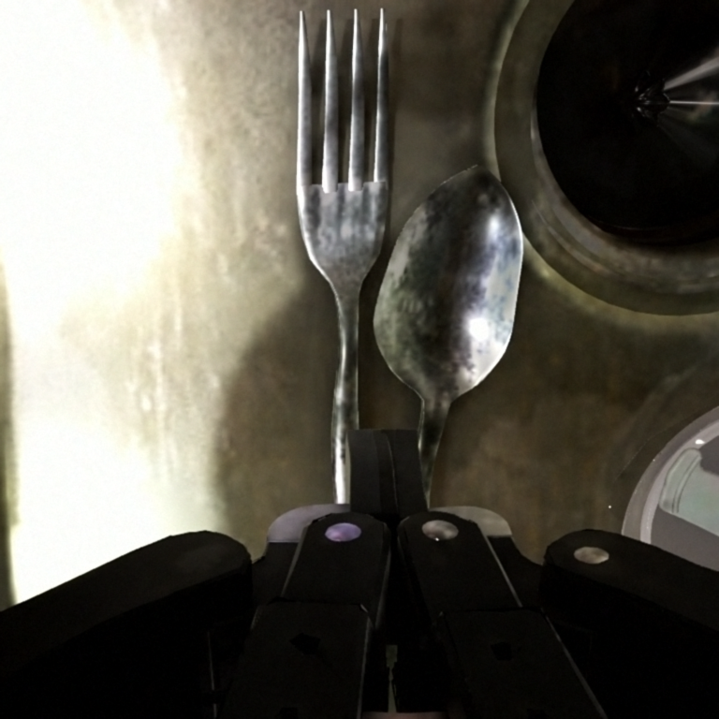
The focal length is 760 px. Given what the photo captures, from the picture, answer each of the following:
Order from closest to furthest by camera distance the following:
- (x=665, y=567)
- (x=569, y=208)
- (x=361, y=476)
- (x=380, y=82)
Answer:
1. (x=665, y=567)
2. (x=361, y=476)
3. (x=380, y=82)
4. (x=569, y=208)

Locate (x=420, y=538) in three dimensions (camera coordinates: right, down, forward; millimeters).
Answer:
(8, 23, 97)

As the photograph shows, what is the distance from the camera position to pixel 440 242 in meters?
0.198

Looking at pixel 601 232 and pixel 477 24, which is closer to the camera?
pixel 477 24

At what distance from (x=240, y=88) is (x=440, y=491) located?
0.123 m

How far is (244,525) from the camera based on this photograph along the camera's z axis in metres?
0.221

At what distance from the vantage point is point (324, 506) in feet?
0.386

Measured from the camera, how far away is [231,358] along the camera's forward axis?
0.682 feet

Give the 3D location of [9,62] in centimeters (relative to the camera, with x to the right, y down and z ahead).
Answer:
(-8.6, -7.3, 18.6)

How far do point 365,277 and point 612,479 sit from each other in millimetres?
93

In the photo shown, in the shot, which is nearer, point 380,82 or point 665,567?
point 665,567

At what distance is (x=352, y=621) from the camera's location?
7.4 centimetres

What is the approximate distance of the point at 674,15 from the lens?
0.760 feet

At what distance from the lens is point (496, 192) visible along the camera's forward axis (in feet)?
0.624

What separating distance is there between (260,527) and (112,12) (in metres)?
0.142

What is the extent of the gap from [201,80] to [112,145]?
2.8cm

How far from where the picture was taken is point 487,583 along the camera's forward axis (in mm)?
88
